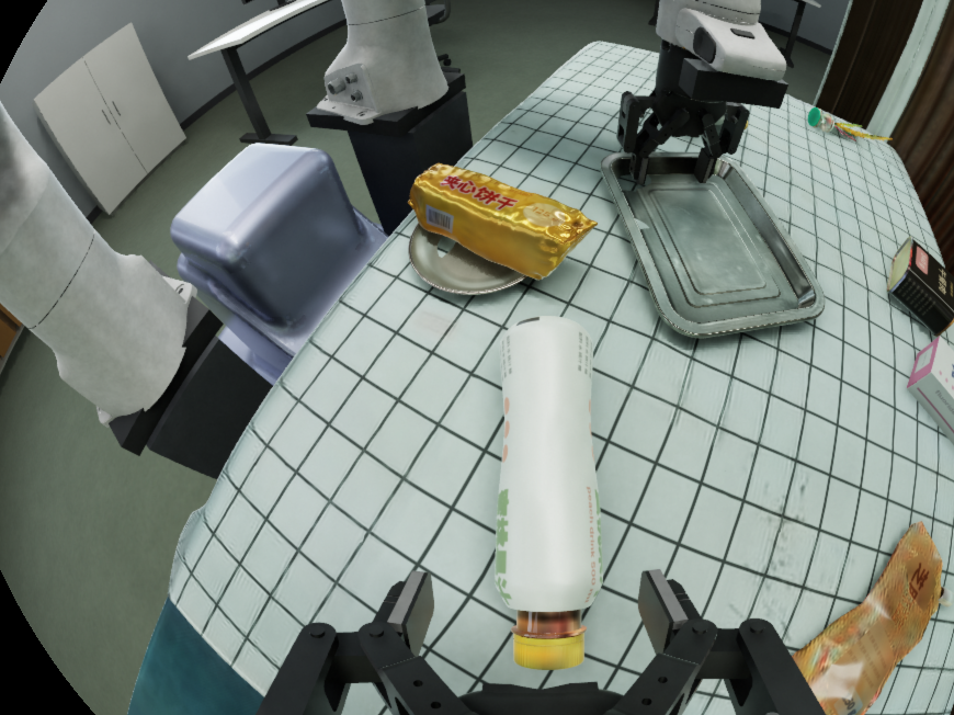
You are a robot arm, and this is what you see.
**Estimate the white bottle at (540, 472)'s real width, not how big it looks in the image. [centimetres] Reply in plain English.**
Edge to edge, the white bottle at (540, 472) spans 5.4 cm.

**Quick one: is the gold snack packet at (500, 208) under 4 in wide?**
Yes.

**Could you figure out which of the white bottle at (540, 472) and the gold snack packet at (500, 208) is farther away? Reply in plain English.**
Between the gold snack packet at (500, 208) and the white bottle at (540, 472), the one that lies farther from the camera is the gold snack packet.

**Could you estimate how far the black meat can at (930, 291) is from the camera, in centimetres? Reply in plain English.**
From where the picture was taken, the black meat can at (930, 291) is about 28.0 cm away.

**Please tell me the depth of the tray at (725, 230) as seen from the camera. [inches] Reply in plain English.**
From the viewpoint of this photo, the tray at (725, 230) is 14.7 in away.

